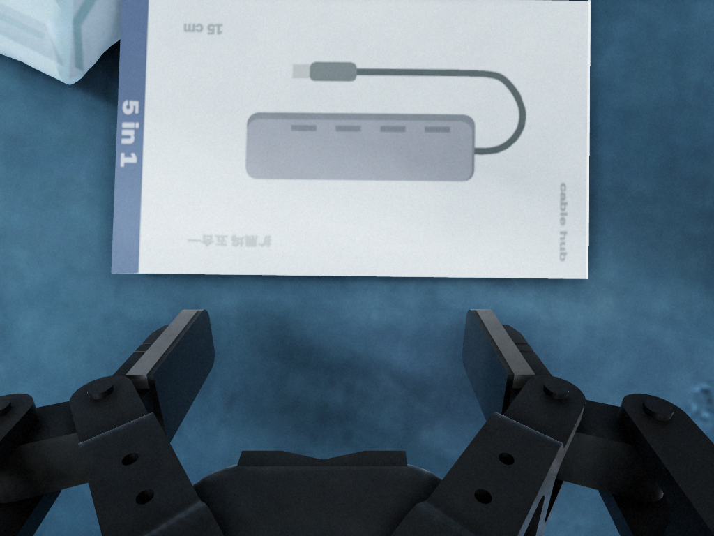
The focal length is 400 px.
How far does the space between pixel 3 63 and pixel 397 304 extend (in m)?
0.204

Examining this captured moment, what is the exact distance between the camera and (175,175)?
15.7 cm

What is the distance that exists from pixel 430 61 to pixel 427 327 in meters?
0.110

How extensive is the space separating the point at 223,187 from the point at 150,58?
0.194ft

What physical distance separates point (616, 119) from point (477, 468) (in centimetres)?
17.8

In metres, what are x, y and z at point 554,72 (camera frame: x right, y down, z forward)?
(0.079, -0.078, 0.160)

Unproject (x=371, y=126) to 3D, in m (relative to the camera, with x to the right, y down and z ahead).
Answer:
(0.006, -0.056, 0.158)

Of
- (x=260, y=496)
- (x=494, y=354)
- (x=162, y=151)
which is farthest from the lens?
(x=162, y=151)

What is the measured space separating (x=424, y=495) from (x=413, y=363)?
0.358ft

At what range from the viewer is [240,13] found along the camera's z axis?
0.159 meters

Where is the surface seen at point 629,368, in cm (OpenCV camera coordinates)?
(12.0, 4.4, 17.5)

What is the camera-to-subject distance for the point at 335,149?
15.8cm

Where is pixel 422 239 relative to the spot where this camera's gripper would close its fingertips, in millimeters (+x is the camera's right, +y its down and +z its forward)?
(32, -32, 18)

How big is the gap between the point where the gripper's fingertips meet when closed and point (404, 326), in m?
0.044

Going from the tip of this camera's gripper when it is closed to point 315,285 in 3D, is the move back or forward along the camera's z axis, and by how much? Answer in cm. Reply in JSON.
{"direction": "forward", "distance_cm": 3.5}

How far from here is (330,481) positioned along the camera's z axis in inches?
2.69

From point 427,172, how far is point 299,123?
54 millimetres

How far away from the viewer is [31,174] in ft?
0.573

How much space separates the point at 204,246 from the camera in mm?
157

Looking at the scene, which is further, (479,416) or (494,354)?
(479,416)

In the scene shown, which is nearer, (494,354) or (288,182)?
(494,354)

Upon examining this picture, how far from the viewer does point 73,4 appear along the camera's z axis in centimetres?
14.8

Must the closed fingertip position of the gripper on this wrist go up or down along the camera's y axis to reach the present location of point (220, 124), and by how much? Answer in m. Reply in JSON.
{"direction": "up", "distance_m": 0.077}

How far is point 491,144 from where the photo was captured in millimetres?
159

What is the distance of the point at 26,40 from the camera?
14.6cm

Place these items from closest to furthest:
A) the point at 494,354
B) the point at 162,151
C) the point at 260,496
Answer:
the point at 260,496
the point at 494,354
the point at 162,151
